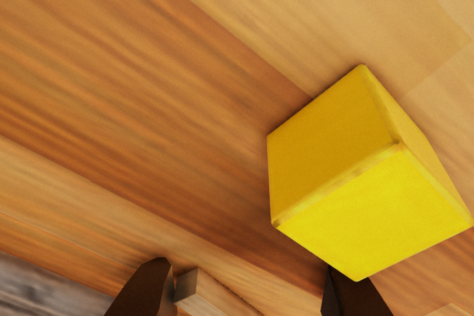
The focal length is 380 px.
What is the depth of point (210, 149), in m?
0.101
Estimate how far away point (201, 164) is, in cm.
10.4
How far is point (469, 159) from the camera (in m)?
0.103
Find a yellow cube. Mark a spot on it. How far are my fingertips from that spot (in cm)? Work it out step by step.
Where the fingertips would meet: pixel (249, 280), depth ≈ 13.4 cm
Yellow cube: pixel (332, 192), depth ≈ 6.9 cm
Forward = object depth - fingertip depth = 6.9 - 13.4 = -6.5 cm
Right of the fingertips ≈ 1.4 cm
Down from the fingertips ≈ -3.6 cm
Total distance = √(forward² + right² + down²) = √((-6.5)² + 1.4² + (-3.6)²) = 7.6 cm
